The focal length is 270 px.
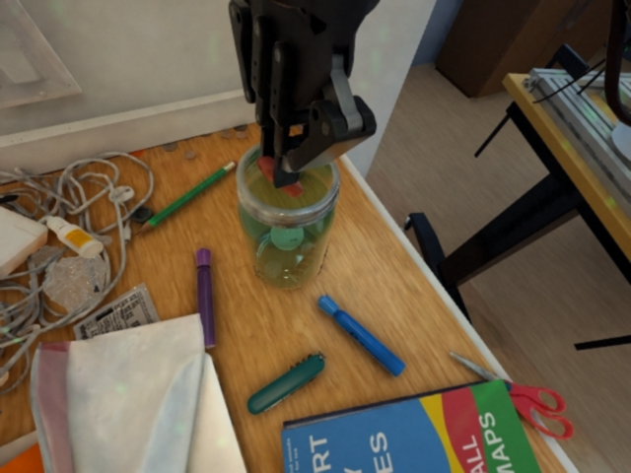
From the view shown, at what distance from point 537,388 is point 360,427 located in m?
0.22

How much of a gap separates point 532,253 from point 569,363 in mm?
485

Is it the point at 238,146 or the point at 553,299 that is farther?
the point at 553,299

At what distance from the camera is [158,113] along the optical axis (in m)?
0.40

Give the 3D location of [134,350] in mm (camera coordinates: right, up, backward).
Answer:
(-184, -116, -277)

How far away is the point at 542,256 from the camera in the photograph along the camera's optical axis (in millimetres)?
1317

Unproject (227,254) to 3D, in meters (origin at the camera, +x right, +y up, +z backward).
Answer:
(-0.118, -0.024, -0.364)

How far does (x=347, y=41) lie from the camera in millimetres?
122

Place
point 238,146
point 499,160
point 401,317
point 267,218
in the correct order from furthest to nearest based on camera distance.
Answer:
point 499,160 → point 238,146 → point 401,317 → point 267,218

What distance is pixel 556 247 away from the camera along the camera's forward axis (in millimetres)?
1352

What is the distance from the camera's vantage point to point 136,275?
0.34m

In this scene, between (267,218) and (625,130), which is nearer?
(267,218)

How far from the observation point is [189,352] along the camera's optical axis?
0.28 m

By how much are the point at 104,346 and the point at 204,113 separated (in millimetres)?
349

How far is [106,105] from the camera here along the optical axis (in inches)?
14.95

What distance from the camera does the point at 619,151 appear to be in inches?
20.49

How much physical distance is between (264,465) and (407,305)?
23.3 centimetres
